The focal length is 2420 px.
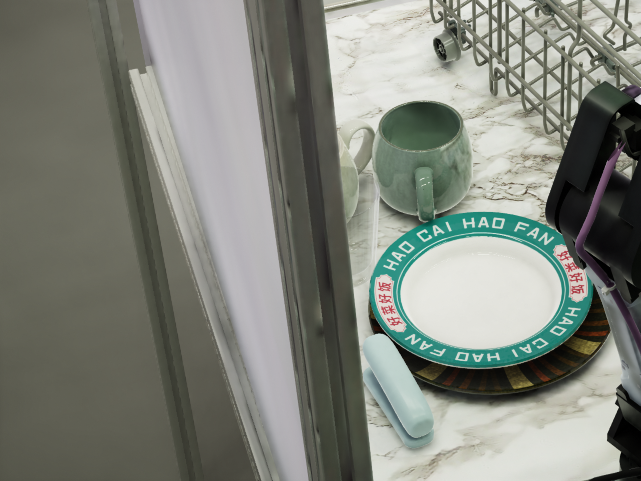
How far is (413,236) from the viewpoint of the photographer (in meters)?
2.281

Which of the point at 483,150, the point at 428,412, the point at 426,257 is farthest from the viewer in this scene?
the point at 483,150

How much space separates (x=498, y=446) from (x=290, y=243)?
34.69 inches

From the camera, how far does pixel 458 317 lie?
2.225m

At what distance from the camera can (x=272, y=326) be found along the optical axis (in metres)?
1.872

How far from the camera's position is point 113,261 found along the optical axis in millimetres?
3485

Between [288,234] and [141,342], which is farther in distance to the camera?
[141,342]

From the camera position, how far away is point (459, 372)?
2184 mm

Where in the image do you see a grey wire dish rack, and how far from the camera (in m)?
[452,48], 2.493 m

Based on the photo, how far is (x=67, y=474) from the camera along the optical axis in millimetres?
3188

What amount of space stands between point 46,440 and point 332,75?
0.918 m

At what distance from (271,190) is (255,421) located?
3.127 feet

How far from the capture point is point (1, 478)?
3190 mm

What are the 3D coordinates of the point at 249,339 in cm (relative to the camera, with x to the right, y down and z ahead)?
(-6.3, 8.8, 214.6)

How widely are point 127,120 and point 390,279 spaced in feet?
1.848

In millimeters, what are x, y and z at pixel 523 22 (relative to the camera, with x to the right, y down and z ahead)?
(195, -209, 2322)

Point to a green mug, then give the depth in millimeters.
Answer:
[429,184], 2271 millimeters

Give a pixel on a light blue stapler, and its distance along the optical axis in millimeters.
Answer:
[392, 401], 2125 millimeters

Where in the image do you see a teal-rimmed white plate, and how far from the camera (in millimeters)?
(519, 313), 2224 millimeters

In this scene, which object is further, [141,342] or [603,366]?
[141,342]

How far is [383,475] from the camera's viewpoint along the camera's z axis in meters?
2.112
